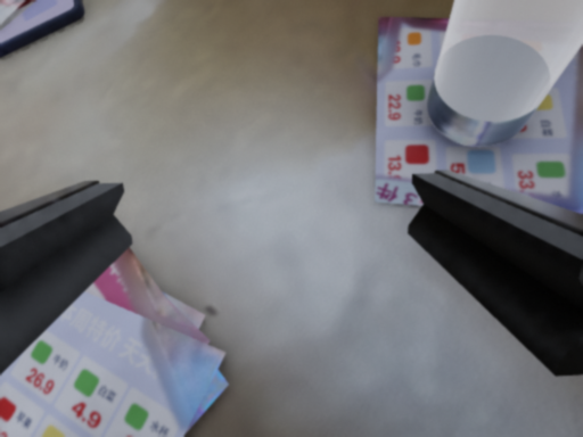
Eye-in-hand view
Let me know the depth of pixel column 568, row 100.
A) 0.033 m B) 0.219 m C) 0.062 m D) 0.117 m
Answer:
B) 0.219 m
Is pixel column 191, row 402 farther from the camera than pixel column 495, row 313?
A) No B) Yes
Answer:
B) Yes
the depth at pixel column 54, row 288?
A) 0.339 m B) 0.079 m C) 0.163 m D) 0.038 m
Answer:
B) 0.079 m
I need to know: is pixel column 512, row 285 over 0.11 m from the camera?
A) No B) Yes
Answer:
A) No
Who's farther from the camera here, pixel column 133, row 384 or pixel column 80, row 219?
A) pixel column 80, row 219 B) pixel column 133, row 384
Answer:
B) pixel column 133, row 384
how far apart pixel column 512, row 285 and pixel column 80, row 219
A) 0.156 m B) 0.253 m C) 0.097 m D) 0.060 m
Answer:
C) 0.097 m
Find the distance between pixel column 133, row 384 and pixel column 191, row 402.
A) 0.036 m B) 0.127 m C) 0.068 m
Answer:
A) 0.036 m
How far is pixel column 568, row 100 from pixel column 495, row 313?
A) 0.212 m B) 0.362 m
Answer:
A) 0.212 m
